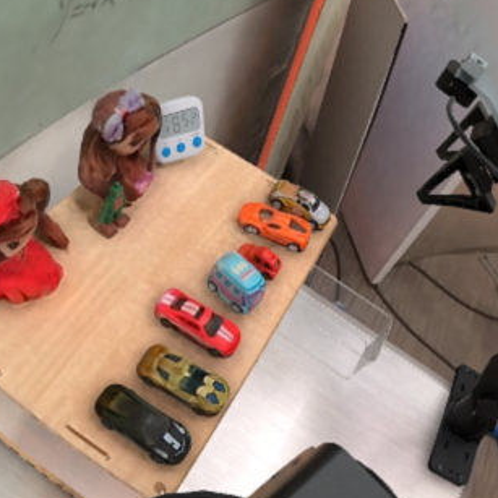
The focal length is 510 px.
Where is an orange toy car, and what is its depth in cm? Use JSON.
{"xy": [250, 218], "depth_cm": 45.5}
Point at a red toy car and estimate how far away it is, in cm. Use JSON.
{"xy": [197, 328], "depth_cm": 36.2}
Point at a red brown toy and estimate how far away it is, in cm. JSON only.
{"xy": [8, 270], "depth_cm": 33.3}
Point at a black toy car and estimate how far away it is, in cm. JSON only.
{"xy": [148, 437], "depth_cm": 29.8}
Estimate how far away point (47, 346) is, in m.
0.330
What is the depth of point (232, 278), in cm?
38.6
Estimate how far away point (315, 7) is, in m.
0.876
